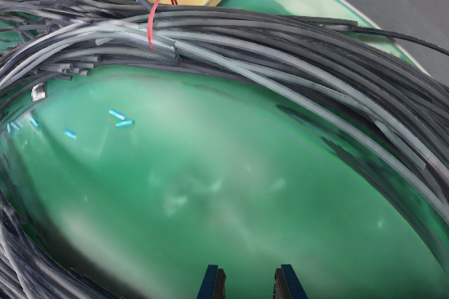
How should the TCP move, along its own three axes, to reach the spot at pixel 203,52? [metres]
0.021 m left; 0.102 m up; 0.038 m forward
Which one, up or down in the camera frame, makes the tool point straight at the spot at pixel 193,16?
Up
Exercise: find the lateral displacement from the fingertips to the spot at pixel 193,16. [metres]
0.027 m left
